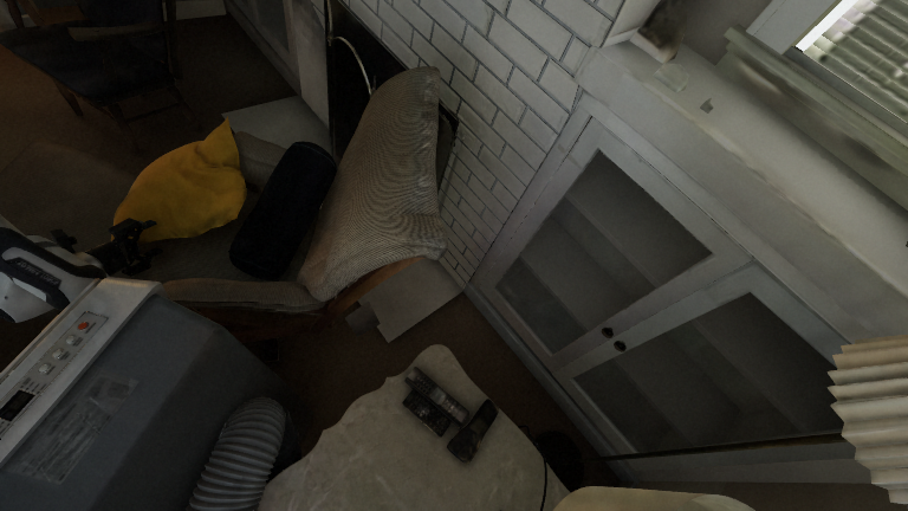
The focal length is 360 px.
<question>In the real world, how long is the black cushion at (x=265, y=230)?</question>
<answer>439 millimetres</answer>
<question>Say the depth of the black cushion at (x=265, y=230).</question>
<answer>1076 millimetres</answer>
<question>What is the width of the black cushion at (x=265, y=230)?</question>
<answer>176 millimetres</answer>
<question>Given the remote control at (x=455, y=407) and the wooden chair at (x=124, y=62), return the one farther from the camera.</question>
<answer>the wooden chair</answer>
